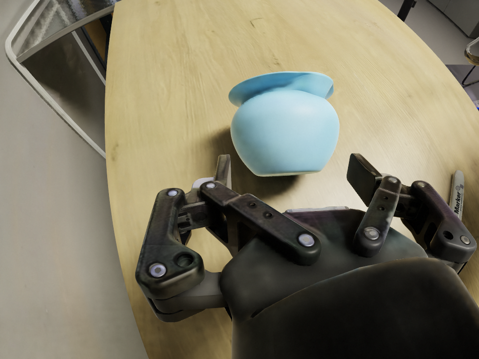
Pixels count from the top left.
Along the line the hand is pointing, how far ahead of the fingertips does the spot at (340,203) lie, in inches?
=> Roughly 1.4 in.
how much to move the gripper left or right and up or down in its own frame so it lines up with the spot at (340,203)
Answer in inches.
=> Move 2.8 in right and 2.6 in down.
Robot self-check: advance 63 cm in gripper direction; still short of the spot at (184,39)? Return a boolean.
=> False
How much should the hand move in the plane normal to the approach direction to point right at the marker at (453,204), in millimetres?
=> It's 237 mm right and 63 mm down.
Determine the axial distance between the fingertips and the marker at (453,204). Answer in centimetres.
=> I'd say 1.7 cm.
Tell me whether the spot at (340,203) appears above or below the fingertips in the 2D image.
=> In the 2D image, the spot at (340,203) is below the fingertips.
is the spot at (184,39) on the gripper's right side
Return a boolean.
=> False
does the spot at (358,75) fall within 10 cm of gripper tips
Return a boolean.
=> False
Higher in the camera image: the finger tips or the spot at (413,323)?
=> The finger tips are higher in the camera image.
